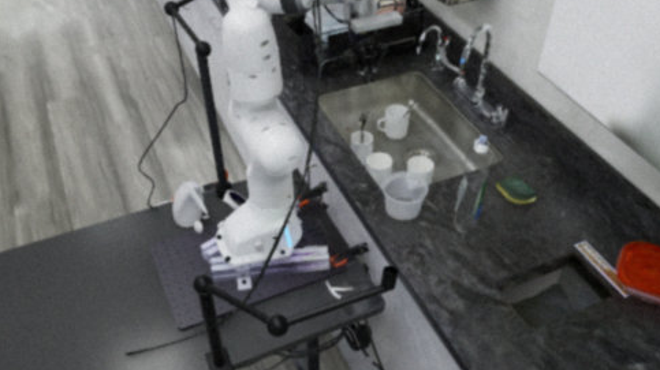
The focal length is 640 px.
Before I do anything, I need to know how wide the clear plastic tub is. Use m.
The breadth of the clear plastic tub is about 0.11 metres.

At what distance from the camera does the clear plastic tub appear in m?
By my estimate, the clear plastic tub is 1.69 metres from the camera.

